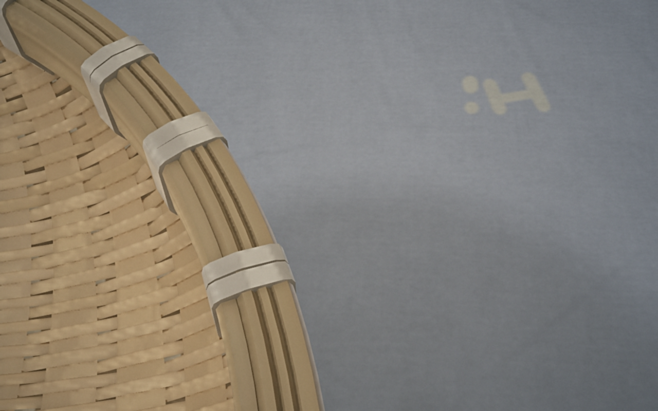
Seen from the camera, the point at (365, 0) lies at a depth of 45 cm.
The camera depth at the point at (68, 198) is 17 cm.
The straight-line distance between the point at (449, 379) and the point at (233, 163) is 22 cm.
Along the camera's viewing axis, the point at (215, 395) is 13 cm out.
The camera is separated from the point at (114, 299) by 16 cm.
The camera's distance to the point at (449, 379) is greater than its distance to the point at (233, 163) by 19 cm.
